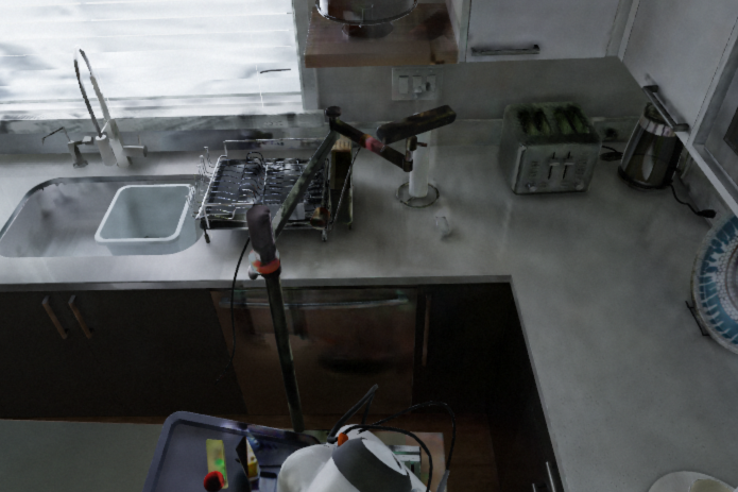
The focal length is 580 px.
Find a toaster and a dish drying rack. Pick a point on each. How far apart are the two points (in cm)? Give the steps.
Toaster: pixel (566, 134), depth: about 180.0 cm
Dish drying rack: pixel (243, 192), depth: about 187.0 cm
Offset in the image plane: about 103.3 cm
Depth offset = 187.0 - 180.0 = 7.0 cm
Total distance = sqrt(offset in the image plane^2 + depth offset^2) = sqrt(103.3^2 + 7.0^2) = 103.5 cm
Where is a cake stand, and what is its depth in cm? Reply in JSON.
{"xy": [379, 29], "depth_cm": 163.9}
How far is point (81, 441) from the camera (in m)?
1.462
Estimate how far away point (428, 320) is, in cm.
175.4
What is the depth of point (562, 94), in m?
1.989
